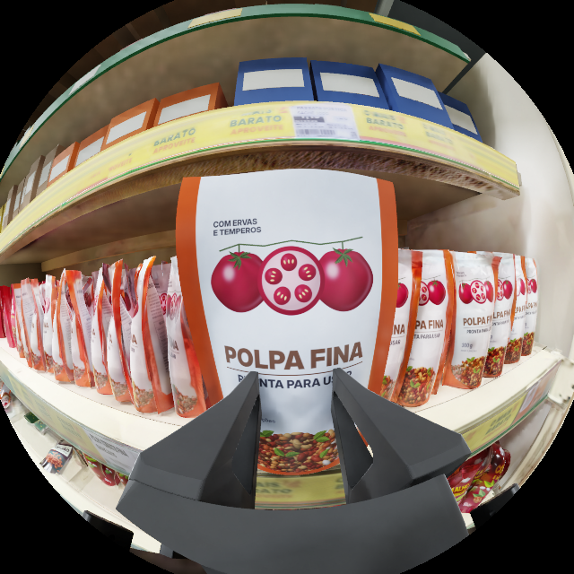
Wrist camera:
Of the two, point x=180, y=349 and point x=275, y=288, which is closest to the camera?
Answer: point x=275, y=288
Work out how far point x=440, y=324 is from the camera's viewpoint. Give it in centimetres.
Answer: 18.7
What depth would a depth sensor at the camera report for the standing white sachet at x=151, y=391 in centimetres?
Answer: 17.9
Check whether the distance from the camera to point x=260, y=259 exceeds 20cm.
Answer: Nope
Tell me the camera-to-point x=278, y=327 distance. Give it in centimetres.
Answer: 9.2
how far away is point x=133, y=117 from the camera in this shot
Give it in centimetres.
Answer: 23.8
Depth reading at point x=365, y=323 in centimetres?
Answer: 9.8
